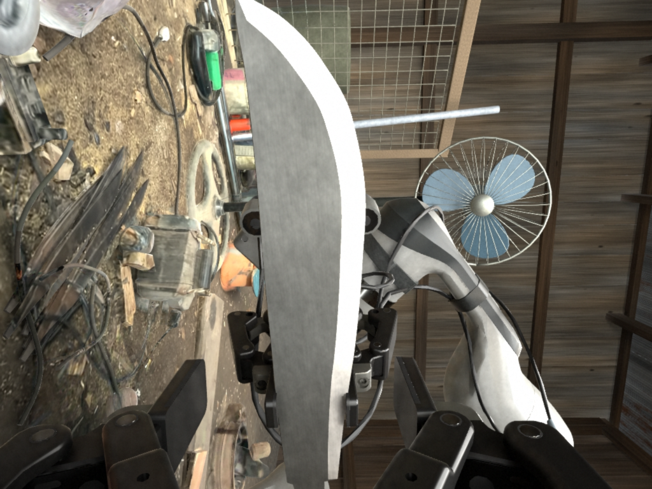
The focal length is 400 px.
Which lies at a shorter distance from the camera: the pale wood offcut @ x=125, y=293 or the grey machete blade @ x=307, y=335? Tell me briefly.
Going with the grey machete blade.
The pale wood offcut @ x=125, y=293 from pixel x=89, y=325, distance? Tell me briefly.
Close to 0.100 m.
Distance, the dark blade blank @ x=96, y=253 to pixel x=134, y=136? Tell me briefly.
They're about 0.299 m apart.
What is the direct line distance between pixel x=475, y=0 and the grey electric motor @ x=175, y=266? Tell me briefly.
About 1.369 m apart.
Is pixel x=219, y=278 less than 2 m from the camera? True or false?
True
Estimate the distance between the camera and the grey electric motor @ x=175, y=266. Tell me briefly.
The camera is 0.801 m from the grey electric motor @ x=175, y=266.
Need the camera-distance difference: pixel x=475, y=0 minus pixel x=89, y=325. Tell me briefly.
0.733 m more distance.
